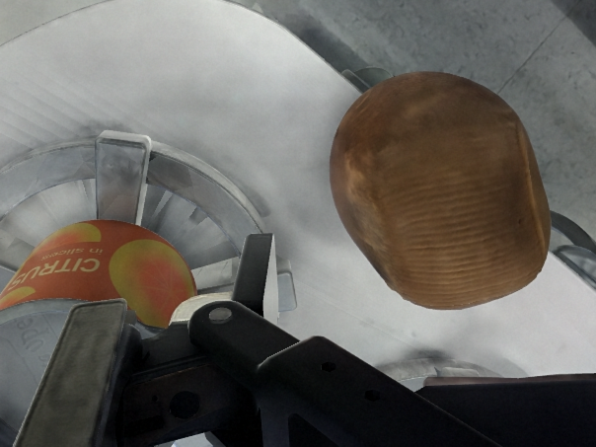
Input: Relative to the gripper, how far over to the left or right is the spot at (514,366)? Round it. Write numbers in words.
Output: Right: six centimetres.
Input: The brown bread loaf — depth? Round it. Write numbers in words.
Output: Eighteen centimetres.
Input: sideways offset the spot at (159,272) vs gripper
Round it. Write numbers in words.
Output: Left: eight centimetres.
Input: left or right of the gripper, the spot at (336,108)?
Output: Left.
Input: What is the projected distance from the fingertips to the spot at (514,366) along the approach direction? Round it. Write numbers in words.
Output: Eight centimetres.
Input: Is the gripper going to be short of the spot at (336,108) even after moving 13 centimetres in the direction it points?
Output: No.
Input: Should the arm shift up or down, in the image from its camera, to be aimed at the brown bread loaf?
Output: Up.
